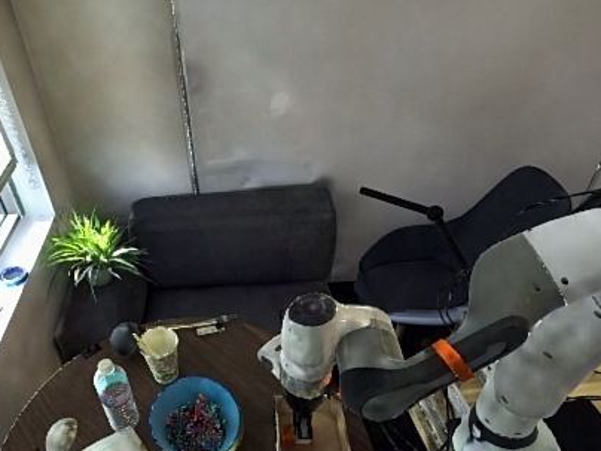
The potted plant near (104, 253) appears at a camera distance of 1.76 m.
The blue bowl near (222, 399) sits 0.95 m from the camera.
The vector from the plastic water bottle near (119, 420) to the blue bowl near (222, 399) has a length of 0.22 m.
